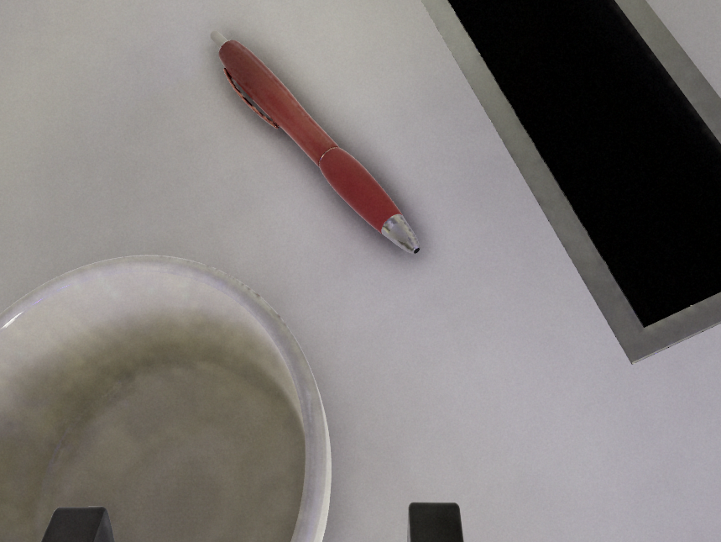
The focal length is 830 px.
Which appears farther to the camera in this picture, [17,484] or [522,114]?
[522,114]

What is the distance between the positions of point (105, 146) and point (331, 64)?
10.2 cm

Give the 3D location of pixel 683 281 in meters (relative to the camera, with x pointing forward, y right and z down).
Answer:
(0.837, 0.328, 0.010)

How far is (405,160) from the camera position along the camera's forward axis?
309mm

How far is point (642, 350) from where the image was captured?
0.842 feet

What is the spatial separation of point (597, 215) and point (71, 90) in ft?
2.477

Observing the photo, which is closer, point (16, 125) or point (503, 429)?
point (503, 429)

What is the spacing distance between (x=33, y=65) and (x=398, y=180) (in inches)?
7.58

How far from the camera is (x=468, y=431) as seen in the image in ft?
0.861

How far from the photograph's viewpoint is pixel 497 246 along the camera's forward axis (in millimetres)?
285

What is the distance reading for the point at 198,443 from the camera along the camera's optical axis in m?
0.278

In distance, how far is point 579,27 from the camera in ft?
1.202

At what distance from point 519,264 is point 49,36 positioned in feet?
0.824

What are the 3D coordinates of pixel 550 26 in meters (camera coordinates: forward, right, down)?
(0.413, 0.094, -0.121)

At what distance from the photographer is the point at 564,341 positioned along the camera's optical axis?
265 mm

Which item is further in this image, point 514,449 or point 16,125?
point 16,125

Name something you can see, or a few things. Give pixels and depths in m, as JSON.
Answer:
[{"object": "red pen", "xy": [250, 81], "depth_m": 0.328}]

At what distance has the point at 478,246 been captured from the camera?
28.7cm
